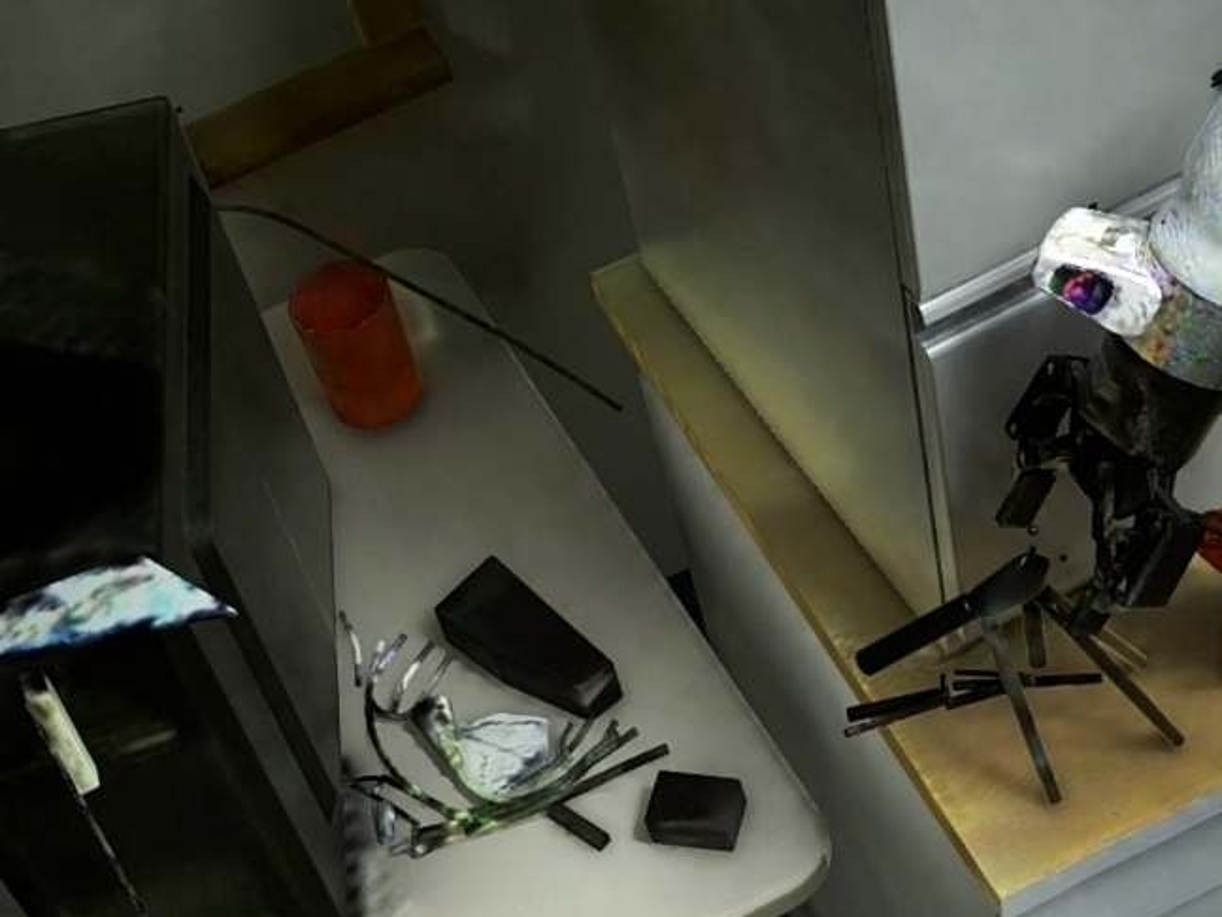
### open gripper how much for the small black box at (696, 802)? I need it in m.
About 0.07 metres, judging by the image.

### Not the length, the width: how wide is the black box at (559, 674)? I need it in m.
It measures about 0.07 metres.

### Out of the red tumbler and the long black cylinder, which one is the farther away?
The more distant is the red tumbler.

